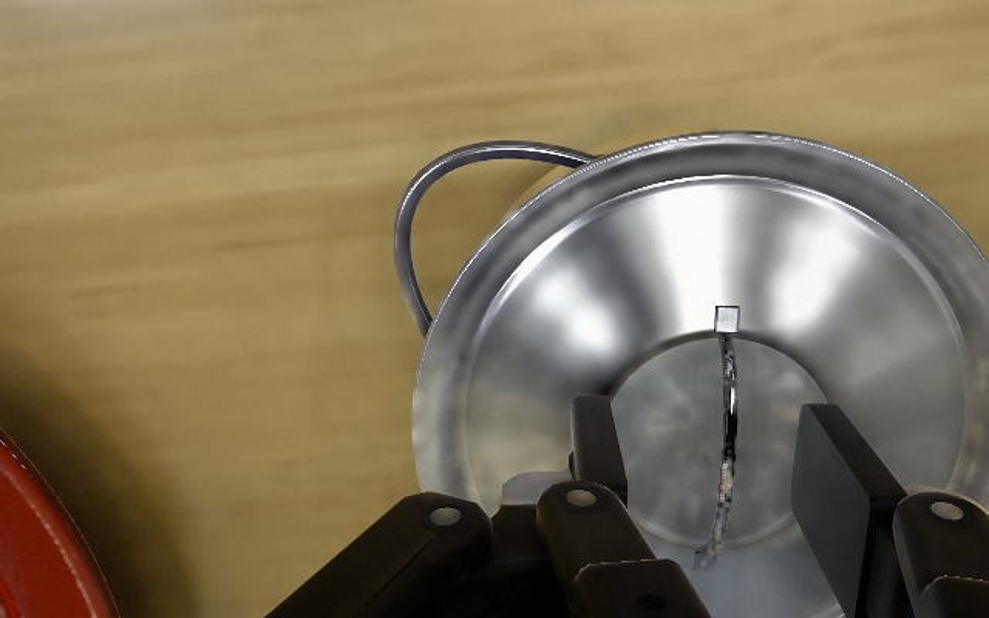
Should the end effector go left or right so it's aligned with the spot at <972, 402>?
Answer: right
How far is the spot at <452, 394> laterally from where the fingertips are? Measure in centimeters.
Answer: 4.8 centimeters left
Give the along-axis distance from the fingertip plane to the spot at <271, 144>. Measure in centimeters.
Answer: 7.0 centimeters
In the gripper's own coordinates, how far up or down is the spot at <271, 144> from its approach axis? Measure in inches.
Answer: 1.8 inches up
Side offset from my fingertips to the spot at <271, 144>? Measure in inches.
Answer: 3.9 inches left
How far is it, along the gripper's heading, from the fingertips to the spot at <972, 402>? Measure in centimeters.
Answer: 1.5 centimeters
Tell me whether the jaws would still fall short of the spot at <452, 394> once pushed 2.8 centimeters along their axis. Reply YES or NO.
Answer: NO
